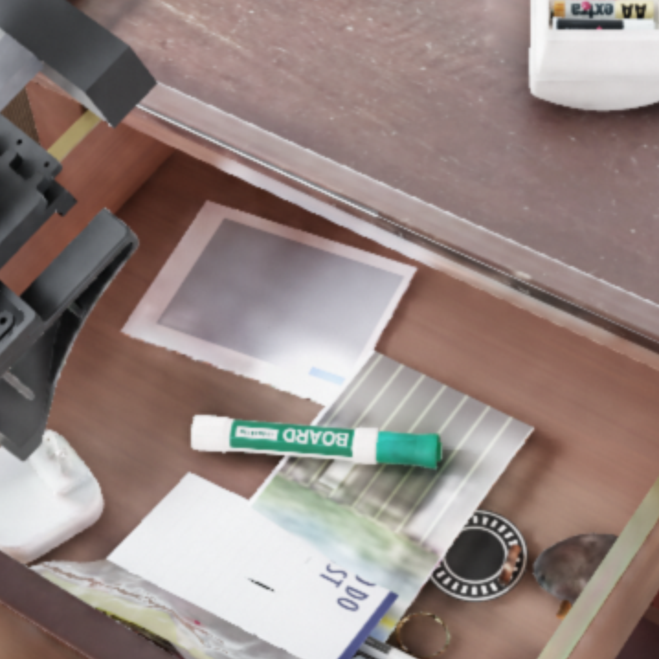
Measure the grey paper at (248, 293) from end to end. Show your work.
Physical span ≈ 12.8 cm
Edge pixels: (164, 264), (378, 339)
Span in pixels = √((378 − 164)² + (339 − 264)²) = 227 px
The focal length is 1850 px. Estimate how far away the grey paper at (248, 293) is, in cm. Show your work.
Distance from the camera = focal length × physical span / span in pixels = 1850 × 12.8 / 227 = 104.3 cm
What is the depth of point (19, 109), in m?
1.499
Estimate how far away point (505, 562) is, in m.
0.877
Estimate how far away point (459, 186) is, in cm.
89.0
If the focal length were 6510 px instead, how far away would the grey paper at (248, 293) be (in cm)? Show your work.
Distance from the camera = focal length × physical span / span in pixels = 6510 × 12.8 / 227 = 367.1 cm
